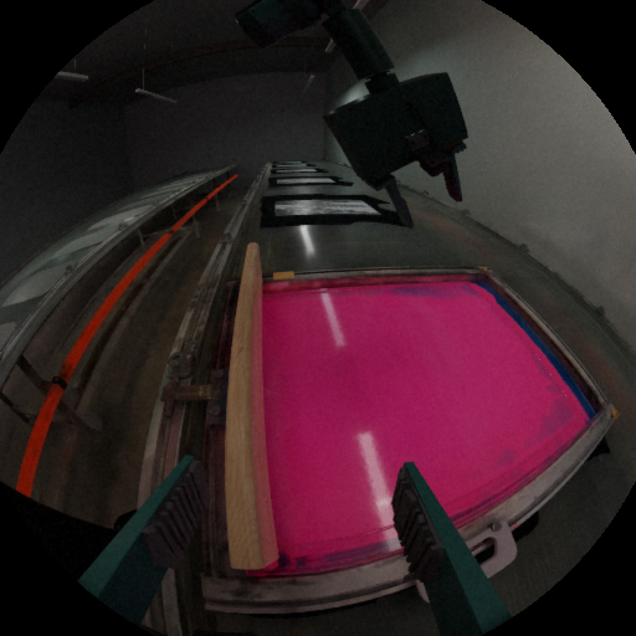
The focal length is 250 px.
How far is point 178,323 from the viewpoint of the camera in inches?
63.12

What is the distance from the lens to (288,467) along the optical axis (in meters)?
0.25

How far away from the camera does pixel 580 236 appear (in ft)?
2.02

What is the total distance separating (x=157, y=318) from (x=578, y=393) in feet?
7.40

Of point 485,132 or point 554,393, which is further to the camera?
point 485,132

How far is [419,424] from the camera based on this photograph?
0.29 m

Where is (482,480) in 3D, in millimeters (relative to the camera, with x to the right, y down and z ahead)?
(209, 206, 215)

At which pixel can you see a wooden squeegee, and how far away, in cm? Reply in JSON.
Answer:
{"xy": [247, 552], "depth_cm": 9.8}

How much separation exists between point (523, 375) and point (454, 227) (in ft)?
3.00

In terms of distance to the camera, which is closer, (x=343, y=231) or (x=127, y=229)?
(x=343, y=231)

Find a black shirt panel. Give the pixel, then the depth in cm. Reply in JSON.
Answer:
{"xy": [275, 213], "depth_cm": 103.8}

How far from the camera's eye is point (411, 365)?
0.37 m

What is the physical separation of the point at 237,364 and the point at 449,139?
337 mm

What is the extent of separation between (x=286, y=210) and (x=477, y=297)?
891 mm

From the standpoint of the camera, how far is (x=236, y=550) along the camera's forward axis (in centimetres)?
9.7

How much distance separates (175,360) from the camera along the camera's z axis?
311 millimetres

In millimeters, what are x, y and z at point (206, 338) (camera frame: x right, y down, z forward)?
(-197, 36, 404)

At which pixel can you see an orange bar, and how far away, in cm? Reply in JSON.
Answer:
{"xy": [63, 372], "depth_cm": 58.8}

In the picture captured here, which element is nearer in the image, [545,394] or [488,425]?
[488,425]

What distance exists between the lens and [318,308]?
0.48 m
